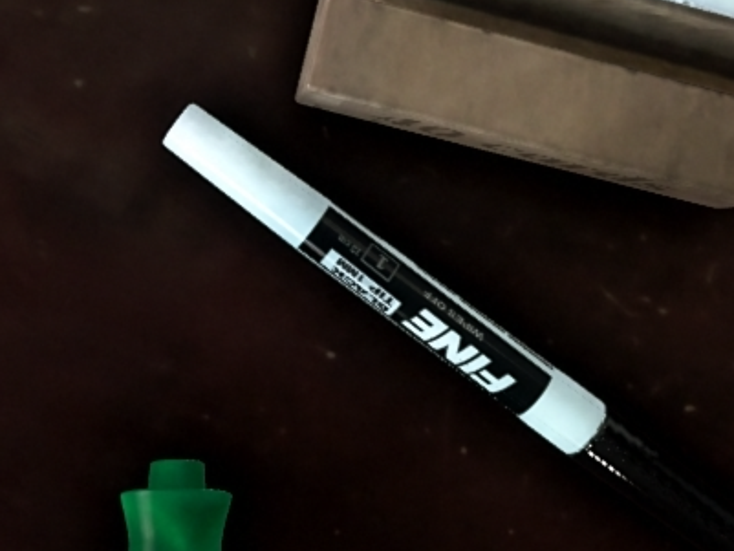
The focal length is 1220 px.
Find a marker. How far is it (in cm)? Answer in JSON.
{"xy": [484, 365], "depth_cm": 20.7}
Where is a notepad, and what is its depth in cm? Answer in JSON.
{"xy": [520, 0], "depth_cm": 20.9}
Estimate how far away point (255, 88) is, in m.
0.21
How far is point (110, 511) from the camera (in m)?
0.21
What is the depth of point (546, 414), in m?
0.21
